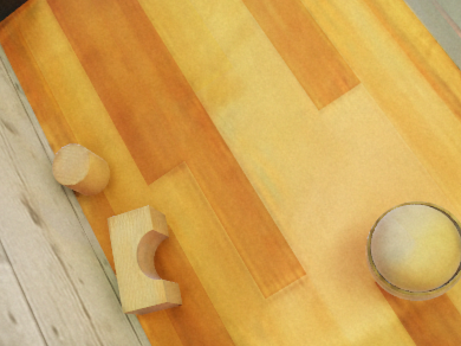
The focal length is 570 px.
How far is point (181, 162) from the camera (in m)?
0.383
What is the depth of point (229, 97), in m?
0.379
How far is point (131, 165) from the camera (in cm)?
39.4
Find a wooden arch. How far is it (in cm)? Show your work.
Location: (137, 286)
Edge pixels: (133, 209), (153, 311)
Size in pixels = √((153 - 133)² + (311 - 209)²) = 104 px
Real size ≈ 6.4 cm
Distance from the camera = focal length × real size / size in pixels = 570 × 6.4 / 104 = 35.1 cm
